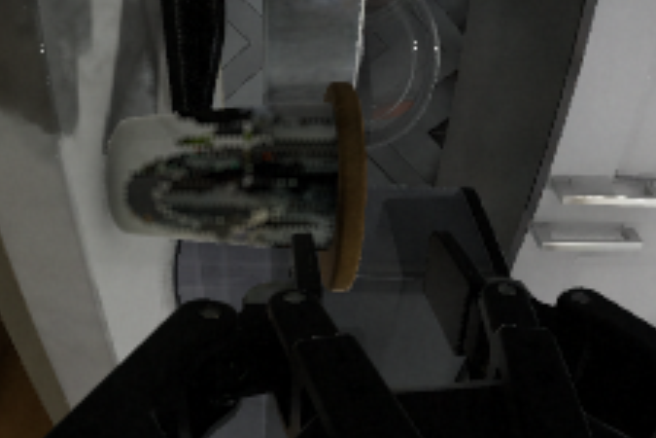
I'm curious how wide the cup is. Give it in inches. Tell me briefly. Around 2.2 inches, I'd say.
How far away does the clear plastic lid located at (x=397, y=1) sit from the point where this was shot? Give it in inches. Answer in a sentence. It's 12.8 inches away.
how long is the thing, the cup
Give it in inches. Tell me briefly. 3.8 inches.
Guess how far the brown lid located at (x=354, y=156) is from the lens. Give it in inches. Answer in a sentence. The camera is 8.3 inches from the brown lid located at (x=354, y=156).
